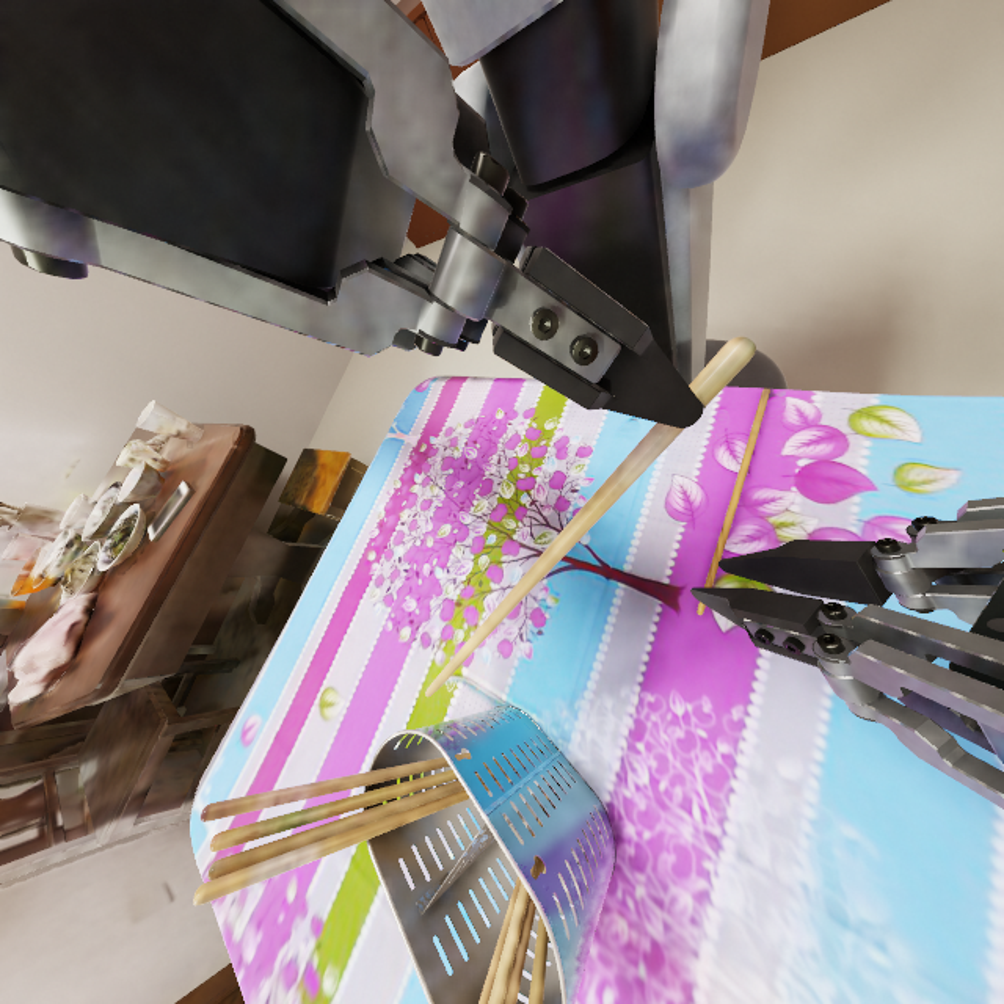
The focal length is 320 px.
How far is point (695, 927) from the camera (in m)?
0.218
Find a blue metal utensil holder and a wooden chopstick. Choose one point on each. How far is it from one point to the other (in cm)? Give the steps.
Blue metal utensil holder: at (568, 962), depth ≈ 14.9 cm
Wooden chopstick: at (424, 783), depth ≈ 22.5 cm
Offset across the image ≈ 8.7 cm
Depth offset = 22.5 - 14.9 = 7.6 cm
Straight-line distance = √(offset across the image² + depth offset²) = √(8.7² + 7.6²) = 11.6 cm
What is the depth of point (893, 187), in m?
1.017
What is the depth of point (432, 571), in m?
0.432
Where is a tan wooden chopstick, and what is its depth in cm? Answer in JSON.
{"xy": [664, 438], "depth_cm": 9.5}
